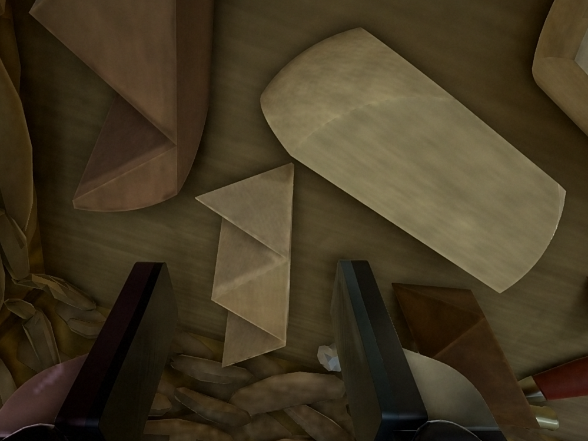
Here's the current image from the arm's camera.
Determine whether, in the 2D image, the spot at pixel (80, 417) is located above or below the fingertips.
below
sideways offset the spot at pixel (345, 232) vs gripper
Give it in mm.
right 26 mm
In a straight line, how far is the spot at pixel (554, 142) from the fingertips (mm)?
79 mm
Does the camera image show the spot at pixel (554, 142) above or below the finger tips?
above
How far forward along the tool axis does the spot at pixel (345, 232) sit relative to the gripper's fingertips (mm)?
11 mm
